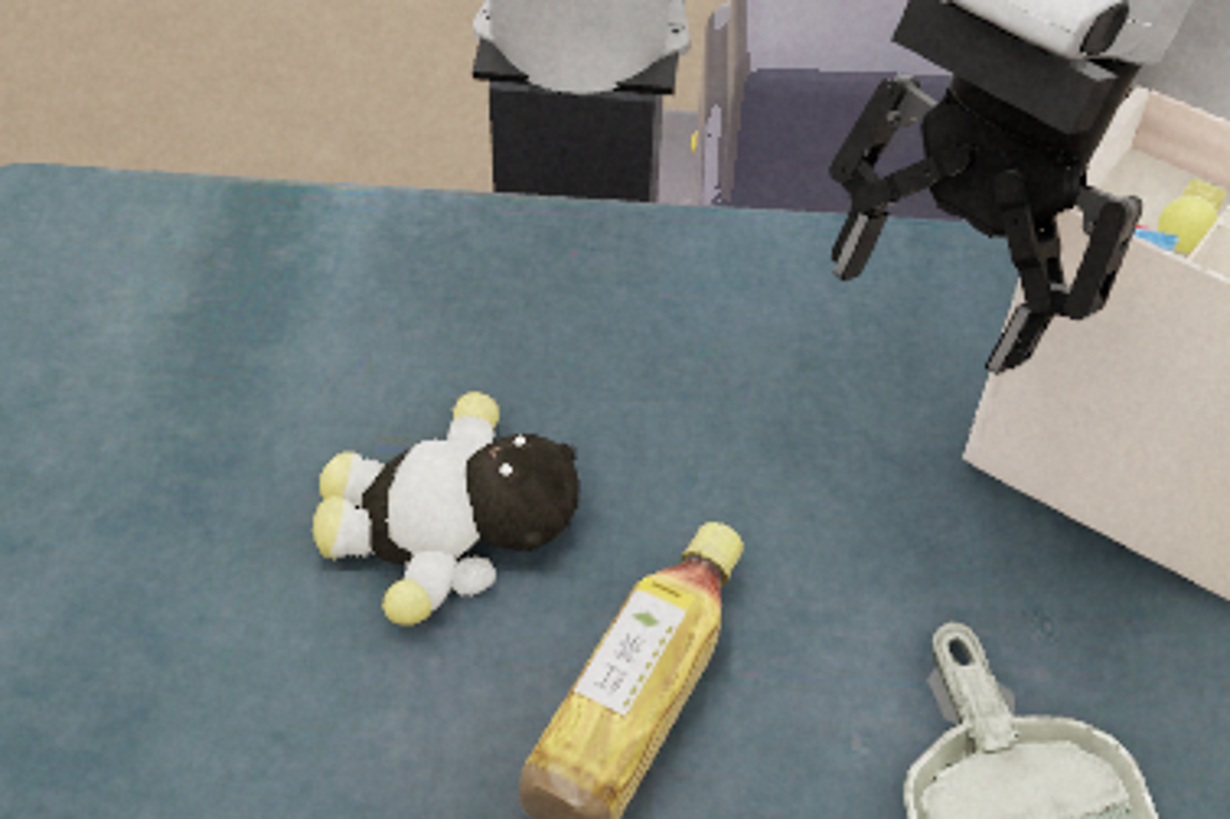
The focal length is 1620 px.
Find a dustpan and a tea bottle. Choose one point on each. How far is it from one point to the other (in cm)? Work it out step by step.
Dustpan: at (1052, 807), depth ~ 92.9 cm
Tea bottle: at (618, 703), depth ~ 92.8 cm
Gap across the image ~ 25.6 cm
Depth gap = 92.9 - 92.8 = 0.1 cm
Distance = sqrt(gap across the image**2 + depth gap**2) = sqrt(25.6**2 + 0.1**2) = 25.6 cm
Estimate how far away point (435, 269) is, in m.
1.222
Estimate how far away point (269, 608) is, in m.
1.035
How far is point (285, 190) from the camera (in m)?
1.276
